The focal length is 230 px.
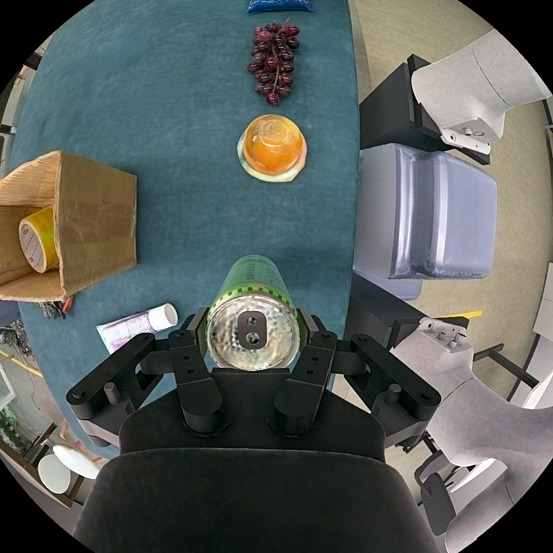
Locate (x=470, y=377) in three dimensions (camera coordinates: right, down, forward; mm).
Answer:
(274, 143, 217)

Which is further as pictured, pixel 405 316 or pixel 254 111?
pixel 405 316

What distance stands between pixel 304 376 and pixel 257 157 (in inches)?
9.33

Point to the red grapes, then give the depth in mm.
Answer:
(268, 72), 227 mm

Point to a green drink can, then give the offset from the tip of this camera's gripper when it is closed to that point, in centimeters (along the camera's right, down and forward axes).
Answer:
(235, 337), offset (-0.8, 0.4, -2.6)

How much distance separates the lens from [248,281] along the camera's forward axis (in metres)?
0.14

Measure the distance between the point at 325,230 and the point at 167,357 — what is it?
0.26 meters

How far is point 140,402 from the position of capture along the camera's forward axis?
80 mm

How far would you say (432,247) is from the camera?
31.0 cm

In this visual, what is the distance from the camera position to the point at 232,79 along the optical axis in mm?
238

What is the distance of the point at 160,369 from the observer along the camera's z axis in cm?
9.9

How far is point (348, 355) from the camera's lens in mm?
104

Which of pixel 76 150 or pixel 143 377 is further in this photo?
pixel 76 150

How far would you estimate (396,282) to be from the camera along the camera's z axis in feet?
2.68

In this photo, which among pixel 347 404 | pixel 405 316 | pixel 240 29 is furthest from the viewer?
pixel 405 316

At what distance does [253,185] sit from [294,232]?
8.3cm

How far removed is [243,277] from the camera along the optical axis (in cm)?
14.6

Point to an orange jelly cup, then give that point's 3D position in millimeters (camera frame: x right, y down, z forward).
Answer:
(275, 142), at (-1, -145, 217)

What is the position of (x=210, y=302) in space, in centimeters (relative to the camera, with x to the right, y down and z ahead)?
(-9.3, 3.7, 31.4)

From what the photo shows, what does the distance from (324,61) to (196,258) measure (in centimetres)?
36.6
